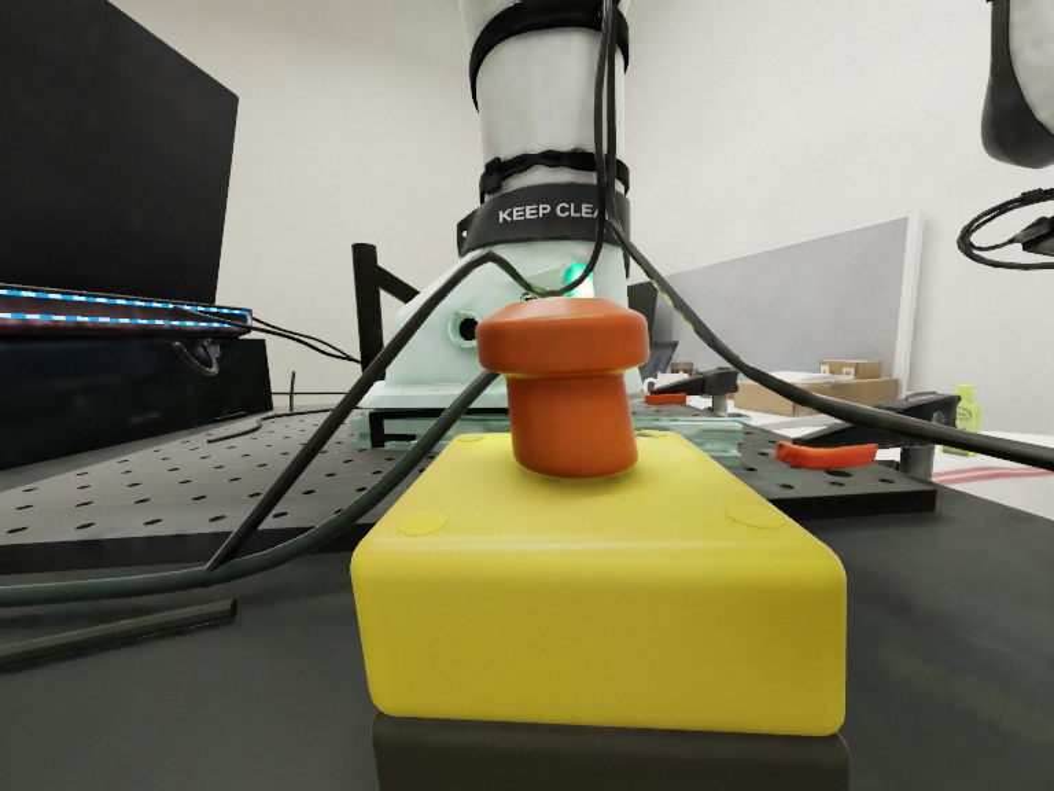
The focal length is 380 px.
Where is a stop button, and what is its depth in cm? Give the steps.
Pixel: (476, 588)
Endpoints: (358, 543), (824, 543)
Size in pixels = 824 - 358 = 466 px
Real size ≈ 6.7 cm
Distance = focal length × real size / size in pixels = 380 × 6.7 / 466 = 5.5 cm
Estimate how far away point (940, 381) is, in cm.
109.4
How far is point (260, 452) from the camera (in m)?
0.264
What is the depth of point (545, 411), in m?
0.077
